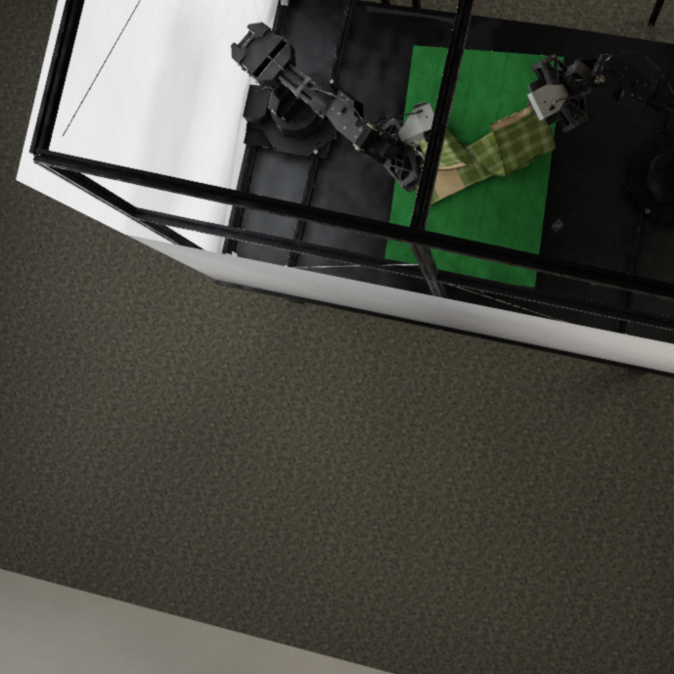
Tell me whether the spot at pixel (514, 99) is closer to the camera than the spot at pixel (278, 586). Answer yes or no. yes
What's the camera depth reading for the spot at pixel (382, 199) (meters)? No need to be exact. ~2.4 meters
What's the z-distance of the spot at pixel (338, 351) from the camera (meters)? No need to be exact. ~3.1 meters
